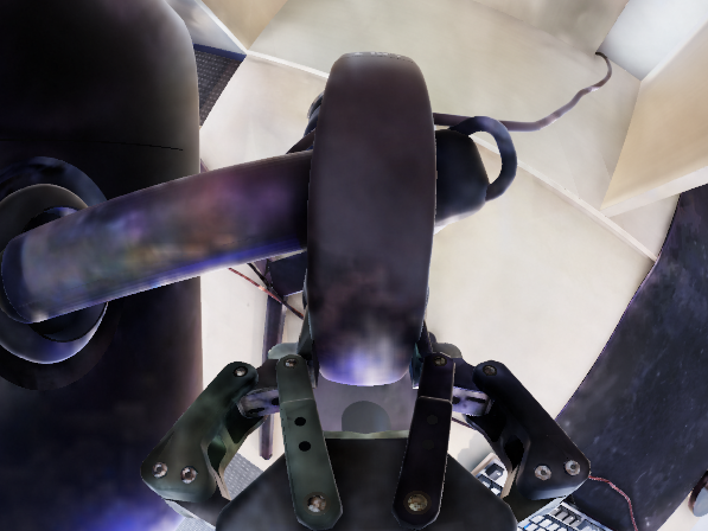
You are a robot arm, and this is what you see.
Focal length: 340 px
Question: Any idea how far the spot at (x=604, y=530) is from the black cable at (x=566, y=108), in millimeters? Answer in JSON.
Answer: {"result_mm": 603}

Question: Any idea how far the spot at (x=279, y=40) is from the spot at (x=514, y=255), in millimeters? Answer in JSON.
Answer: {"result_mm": 481}

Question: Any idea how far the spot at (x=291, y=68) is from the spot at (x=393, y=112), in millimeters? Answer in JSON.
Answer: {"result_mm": 447}

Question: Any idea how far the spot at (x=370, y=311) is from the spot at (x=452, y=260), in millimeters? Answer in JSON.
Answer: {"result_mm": 310}

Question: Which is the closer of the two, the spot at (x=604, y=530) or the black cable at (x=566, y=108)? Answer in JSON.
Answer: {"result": "black cable at (x=566, y=108)"}

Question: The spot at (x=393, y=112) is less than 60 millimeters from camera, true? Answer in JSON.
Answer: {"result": false}

